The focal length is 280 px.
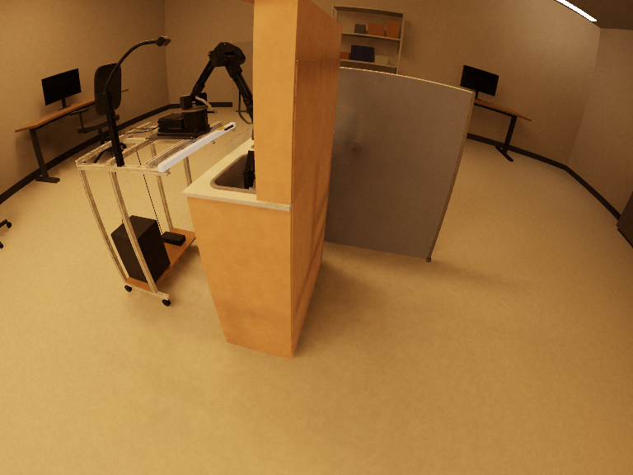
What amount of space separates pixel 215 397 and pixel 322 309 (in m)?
0.594

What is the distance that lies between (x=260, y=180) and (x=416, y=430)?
0.950 metres

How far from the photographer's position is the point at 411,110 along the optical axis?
113.4 centimetres

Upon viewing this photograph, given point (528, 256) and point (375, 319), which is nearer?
point (375, 319)

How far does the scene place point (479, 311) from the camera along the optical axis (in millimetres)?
1230

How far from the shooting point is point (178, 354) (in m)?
0.970

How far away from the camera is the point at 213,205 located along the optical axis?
646 millimetres

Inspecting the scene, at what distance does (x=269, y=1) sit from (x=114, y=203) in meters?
2.141

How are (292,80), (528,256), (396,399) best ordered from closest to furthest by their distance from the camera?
1. (292,80)
2. (396,399)
3. (528,256)

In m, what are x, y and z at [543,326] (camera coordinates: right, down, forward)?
(1.235, 0.486, 1.123)

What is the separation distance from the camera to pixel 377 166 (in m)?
1.313

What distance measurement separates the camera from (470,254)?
159.6 cm

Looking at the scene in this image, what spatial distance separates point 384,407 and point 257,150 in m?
0.924

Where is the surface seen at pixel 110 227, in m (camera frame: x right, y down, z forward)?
(-1.433, -0.072, 1.595)

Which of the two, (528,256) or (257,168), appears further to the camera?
(528,256)

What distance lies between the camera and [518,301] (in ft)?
4.194

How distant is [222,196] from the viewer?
61.9cm

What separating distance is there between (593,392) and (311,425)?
4.664 feet

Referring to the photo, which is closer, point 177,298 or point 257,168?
point 257,168

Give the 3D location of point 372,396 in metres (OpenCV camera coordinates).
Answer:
(0.203, 0.579, 0.900)

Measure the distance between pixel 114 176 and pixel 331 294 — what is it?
3.404ft

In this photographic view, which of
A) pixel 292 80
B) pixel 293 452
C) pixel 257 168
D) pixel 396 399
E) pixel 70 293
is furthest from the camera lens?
pixel 70 293

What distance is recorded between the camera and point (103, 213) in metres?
1.726
